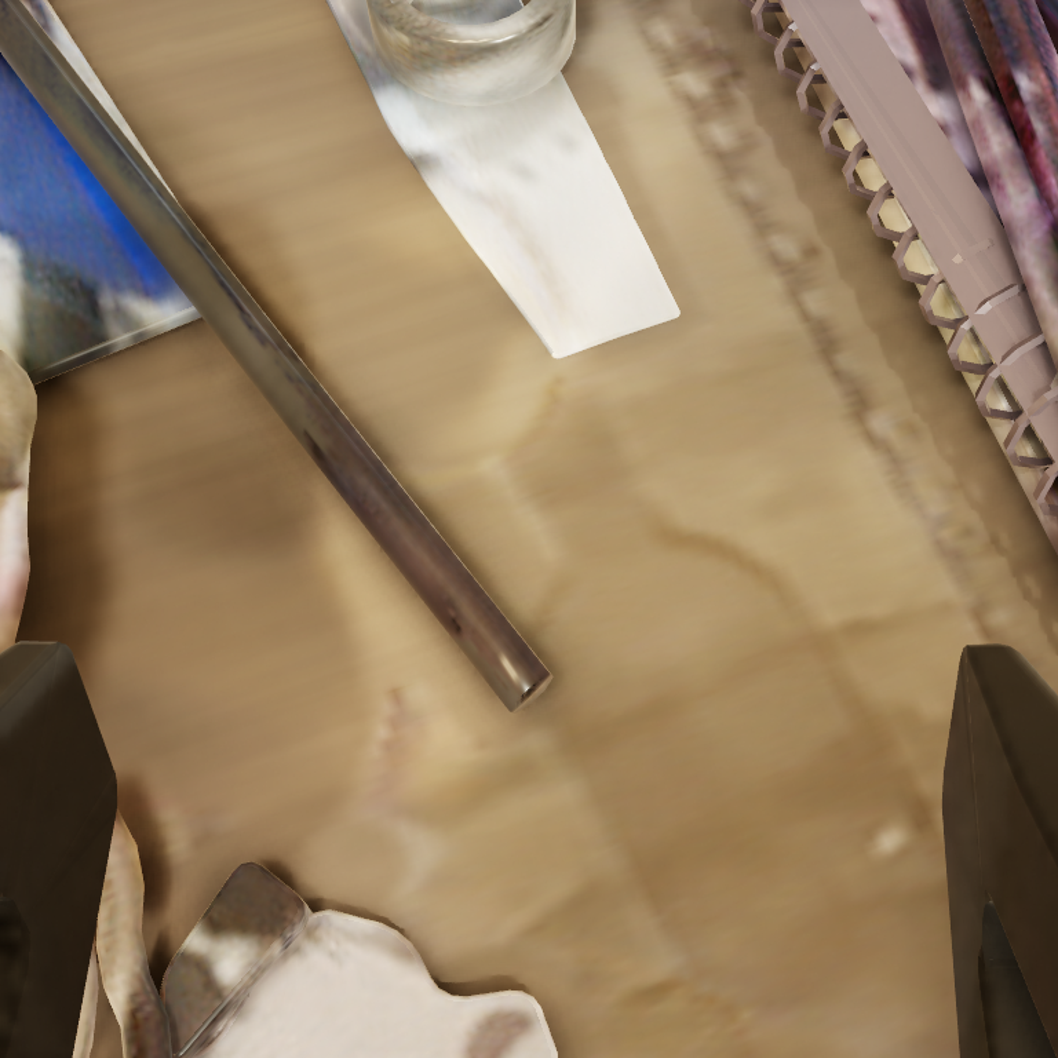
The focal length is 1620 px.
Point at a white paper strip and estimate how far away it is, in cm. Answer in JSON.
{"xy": [542, 229], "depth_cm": 26.8}
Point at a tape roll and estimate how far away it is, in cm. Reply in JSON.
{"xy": [504, 64], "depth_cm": 27.0}
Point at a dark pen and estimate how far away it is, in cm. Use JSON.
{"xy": [475, 615], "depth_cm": 22.9}
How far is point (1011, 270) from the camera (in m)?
0.246
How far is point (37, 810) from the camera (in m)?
0.092
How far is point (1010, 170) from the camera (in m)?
0.247
